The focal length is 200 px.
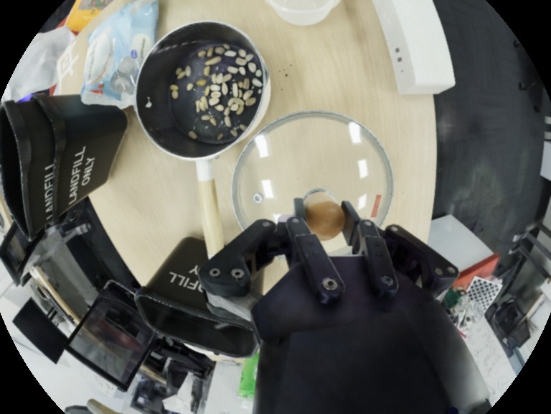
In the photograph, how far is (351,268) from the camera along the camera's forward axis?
89mm

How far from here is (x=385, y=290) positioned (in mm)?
67

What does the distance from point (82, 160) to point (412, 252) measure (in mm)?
379

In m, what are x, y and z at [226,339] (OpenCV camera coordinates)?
(-0.085, 0.229, 0.293)

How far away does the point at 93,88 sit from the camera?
0.164 meters

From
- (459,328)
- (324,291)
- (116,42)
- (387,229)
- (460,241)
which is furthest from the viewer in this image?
(460,241)

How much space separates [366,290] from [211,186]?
8.11 inches

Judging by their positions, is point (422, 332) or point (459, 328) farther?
point (459, 328)

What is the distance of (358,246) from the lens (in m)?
0.126

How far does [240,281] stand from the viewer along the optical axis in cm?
7.9

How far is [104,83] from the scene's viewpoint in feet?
0.564

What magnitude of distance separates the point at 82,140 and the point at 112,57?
0.127m

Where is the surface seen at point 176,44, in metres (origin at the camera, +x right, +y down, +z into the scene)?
(-0.125, -0.204, 0.176)

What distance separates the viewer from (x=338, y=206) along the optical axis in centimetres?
14.8

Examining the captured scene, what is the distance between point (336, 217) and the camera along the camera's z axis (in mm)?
151

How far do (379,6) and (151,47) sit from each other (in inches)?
13.27

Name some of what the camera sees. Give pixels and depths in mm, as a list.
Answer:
- black stacked bins [76, 122]: 150 mm
- white pot [181, 116]: 264 mm
- stacked bin [45, 192]: 140 mm
- white rectangular box [416, 67]: 165 mm

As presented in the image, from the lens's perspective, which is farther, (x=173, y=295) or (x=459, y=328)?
(x=459, y=328)
